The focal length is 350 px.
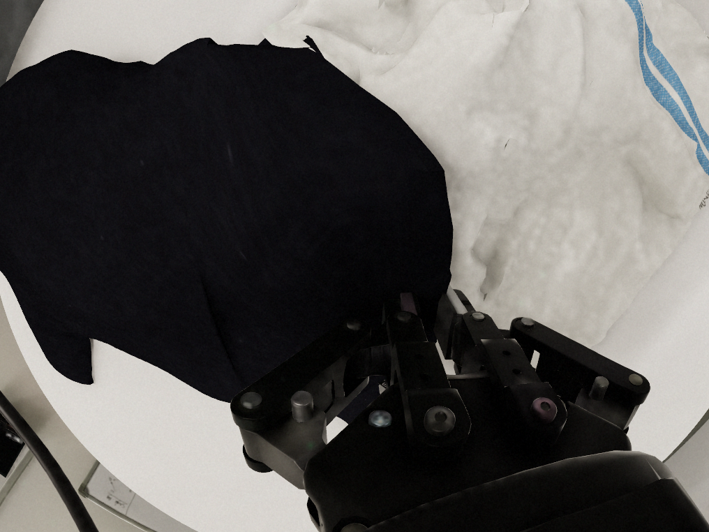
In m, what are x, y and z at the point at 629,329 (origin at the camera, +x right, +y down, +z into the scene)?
(0.228, 0.054, 0.226)

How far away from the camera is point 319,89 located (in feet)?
0.390

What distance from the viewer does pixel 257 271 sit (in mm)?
119

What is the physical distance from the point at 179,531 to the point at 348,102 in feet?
4.125

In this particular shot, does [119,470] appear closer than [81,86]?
No

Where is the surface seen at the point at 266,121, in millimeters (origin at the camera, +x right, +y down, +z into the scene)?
(-31, -50, 113)

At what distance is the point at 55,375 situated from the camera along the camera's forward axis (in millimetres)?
278

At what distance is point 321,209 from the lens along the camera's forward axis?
0.358 ft

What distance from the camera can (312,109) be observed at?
11.4 centimetres

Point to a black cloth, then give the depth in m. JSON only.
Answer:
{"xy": [196, 218], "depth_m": 0.122}

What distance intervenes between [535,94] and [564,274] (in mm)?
127

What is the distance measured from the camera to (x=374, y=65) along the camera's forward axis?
14.0cm

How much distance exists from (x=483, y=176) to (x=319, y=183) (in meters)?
0.069

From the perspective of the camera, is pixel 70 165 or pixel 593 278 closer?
pixel 70 165

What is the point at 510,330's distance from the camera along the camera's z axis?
0.119 meters

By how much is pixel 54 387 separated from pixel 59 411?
5.0cm

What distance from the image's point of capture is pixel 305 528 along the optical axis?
0.355 metres
